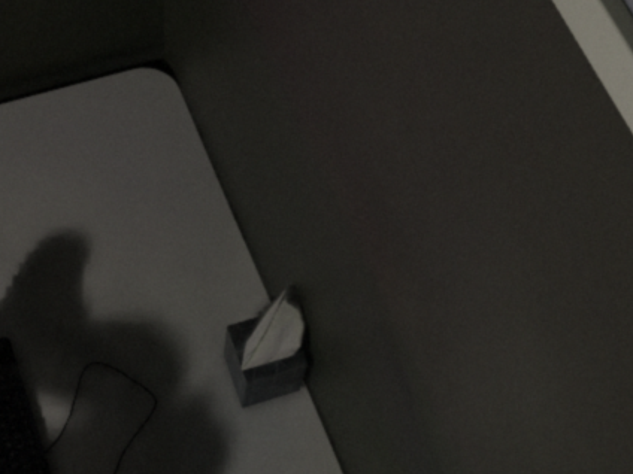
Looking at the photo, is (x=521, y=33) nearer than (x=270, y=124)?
Yes

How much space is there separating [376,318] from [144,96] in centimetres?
97.6

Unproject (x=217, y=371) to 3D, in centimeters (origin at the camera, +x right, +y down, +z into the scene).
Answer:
(-18.3, 24.9, 214.0)

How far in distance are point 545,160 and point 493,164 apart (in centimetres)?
10.7

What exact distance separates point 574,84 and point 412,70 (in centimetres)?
32.8

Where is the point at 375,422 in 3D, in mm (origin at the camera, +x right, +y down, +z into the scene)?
(91, 288, 1801)

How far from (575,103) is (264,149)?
102.8 cm

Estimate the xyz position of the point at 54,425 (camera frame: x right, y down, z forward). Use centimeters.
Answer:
(-46.5, 33.5, 205.7)

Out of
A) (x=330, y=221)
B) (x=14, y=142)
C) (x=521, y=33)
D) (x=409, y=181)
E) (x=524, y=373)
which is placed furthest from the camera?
(x=14, y=142)

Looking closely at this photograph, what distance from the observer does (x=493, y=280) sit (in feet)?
4.017

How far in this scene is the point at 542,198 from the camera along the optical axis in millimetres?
1068

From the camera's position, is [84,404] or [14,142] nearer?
[84,404]

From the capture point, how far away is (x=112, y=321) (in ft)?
7.103

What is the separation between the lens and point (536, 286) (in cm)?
113.2

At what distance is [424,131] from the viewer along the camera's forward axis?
4.208ft

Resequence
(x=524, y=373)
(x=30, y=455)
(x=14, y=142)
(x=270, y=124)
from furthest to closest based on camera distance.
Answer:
1. (x=14, y=142)
2. (x=30, y=455)
3. (x=270, y=124)
4. (x=524, y=373)

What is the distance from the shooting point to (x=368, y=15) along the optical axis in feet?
4.399

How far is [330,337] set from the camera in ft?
6.248

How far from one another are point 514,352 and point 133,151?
50.85 inches

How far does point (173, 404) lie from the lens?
82.69 inches

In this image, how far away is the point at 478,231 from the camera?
122.4 cm

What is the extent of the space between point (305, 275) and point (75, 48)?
78.3 centimetres

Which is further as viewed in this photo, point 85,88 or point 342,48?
point 85,88
